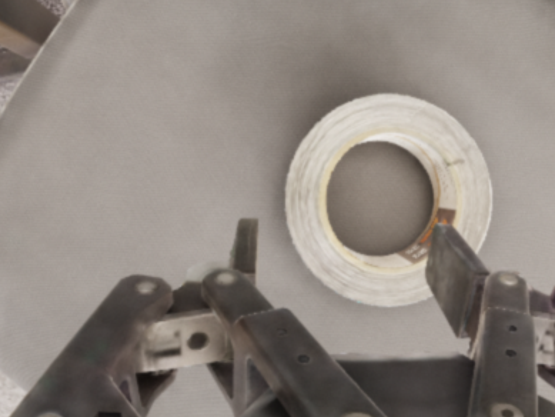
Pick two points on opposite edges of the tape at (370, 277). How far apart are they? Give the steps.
Physical span ≈ 12.0 cm
Edge pixels: (312, 273), (460, 125)
Span in pixels = √((460 - 312)² + (273 - 125)²) = 209 px
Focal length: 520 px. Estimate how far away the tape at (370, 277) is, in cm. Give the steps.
Distance from the camera = focal length · physical span / span in pixels = 520 · 12.0 / 209 = 29.9 cm
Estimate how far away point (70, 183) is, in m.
0.33
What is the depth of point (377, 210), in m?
0.33
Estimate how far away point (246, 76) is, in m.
0.33
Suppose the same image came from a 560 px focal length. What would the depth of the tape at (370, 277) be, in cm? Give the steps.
Distance from the camera = focal length · physical span / span in pixels = 560 · 12.0 / 209 = 32.2 cm
